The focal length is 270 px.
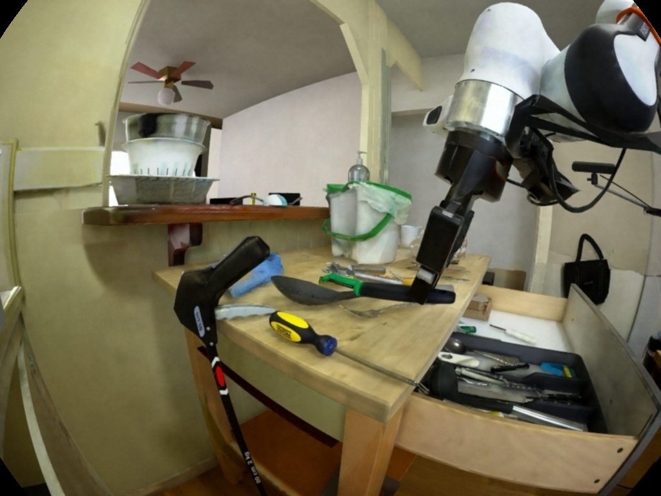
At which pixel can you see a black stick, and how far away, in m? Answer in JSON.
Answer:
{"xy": [195, 285], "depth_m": 0.321}

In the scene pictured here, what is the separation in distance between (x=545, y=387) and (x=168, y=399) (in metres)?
1.052

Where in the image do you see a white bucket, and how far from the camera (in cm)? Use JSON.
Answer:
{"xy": [376, 219], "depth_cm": 73.9}

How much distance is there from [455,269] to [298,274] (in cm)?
43.7

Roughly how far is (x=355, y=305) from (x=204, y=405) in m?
0.621

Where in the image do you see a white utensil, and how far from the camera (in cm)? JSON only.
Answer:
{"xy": [461, 360], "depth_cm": 54.9}

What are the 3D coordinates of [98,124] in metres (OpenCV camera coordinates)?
(-0.577, -0.306, 0.443)

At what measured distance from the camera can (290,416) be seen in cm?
42.9

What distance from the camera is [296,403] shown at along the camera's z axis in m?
0.409

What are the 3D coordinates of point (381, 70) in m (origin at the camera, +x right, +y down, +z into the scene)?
(0.336, -1.165, 1.480)

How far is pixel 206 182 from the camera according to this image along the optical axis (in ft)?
1.795

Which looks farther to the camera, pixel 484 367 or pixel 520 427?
pixel 484 367

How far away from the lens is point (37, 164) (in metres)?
0.326

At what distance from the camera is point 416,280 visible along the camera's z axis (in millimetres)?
266

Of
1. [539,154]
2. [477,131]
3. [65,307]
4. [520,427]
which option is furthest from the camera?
[65,307]

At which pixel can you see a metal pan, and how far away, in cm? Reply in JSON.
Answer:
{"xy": [178, 194], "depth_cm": 51.3}

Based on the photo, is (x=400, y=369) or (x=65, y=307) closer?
(x=400, y=369)

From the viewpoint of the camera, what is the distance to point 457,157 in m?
0.220

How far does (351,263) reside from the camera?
79.9 cm

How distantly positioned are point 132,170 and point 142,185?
0.415 ft

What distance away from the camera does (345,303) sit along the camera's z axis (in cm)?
45.1
